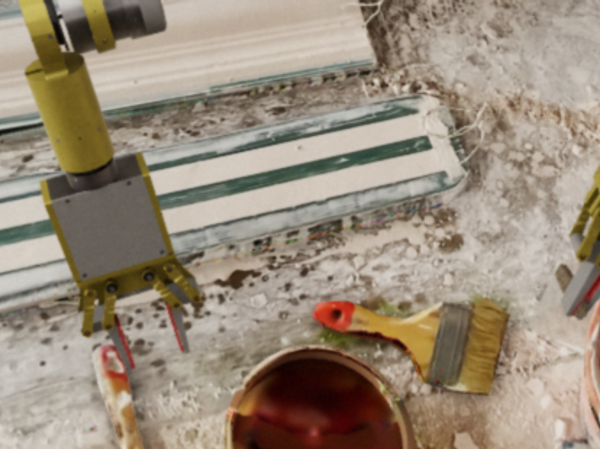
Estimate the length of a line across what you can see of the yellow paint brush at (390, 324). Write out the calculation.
Physical size ≈ 20.4 cm
Opposite edges: (317, 306), (499, 352)
Apparent size = √((499 - 317)² + (352 - 306)²) = 188 px
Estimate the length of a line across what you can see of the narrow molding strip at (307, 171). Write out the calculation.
Physical size ≈ 14.0 cm
Opposite edges: (296, 117), (321, 235)
Apparent size = √((321 - 296)² + (235 - 117)²) = 121 px
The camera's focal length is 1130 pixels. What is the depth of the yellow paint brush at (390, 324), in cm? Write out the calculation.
Distance from the camera = focal length · physical size / apparent size = 1130 · 20.4 / 188 = 122.6 cm
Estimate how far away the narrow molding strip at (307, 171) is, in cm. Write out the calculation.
Distance from the camera = focal length · physical size / apparent size = 1130 · 14.0 / 121 = 130.7 cm
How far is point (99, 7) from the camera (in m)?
0.862
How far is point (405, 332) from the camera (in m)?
1.225
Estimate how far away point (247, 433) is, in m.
1.152
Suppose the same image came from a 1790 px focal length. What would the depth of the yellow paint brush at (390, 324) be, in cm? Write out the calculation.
Distance from the camera = focal length · physical size / apparent size = 1790 · 20.4 / 188 = 194.2 cm
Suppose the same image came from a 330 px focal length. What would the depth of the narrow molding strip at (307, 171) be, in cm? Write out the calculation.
Distance from the camera = focal length · physical size / apparent size = 330 · 14.0 / 121 = 38.2 cm
